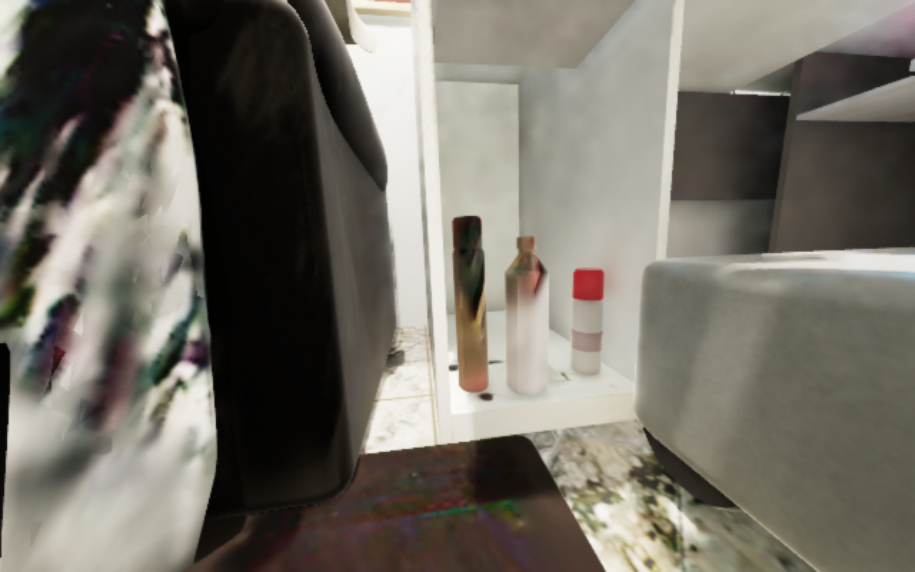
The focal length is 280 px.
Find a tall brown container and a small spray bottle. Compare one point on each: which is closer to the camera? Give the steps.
Tall brown container: pixel (462, 260), depth ≈ 42.2 cm
Small spray bottle: pixel (588, 326), depth ≈ 48.1 cm
Depths: 42.2 < 48.1
Closer to the camera: tall brown container
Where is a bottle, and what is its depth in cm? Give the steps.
Location: (531, 319)
Edges: (526, 236), (526, 396)
Span in the image = 396 - 236 = 160 px
Real span ≈ 24.8 cm
Distance from the camera = focal length × real span / span in the image = 280 × 24.8 / 160 = 43.4 cm
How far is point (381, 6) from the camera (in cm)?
81.8
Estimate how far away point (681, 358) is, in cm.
27.5
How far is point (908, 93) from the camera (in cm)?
68.6
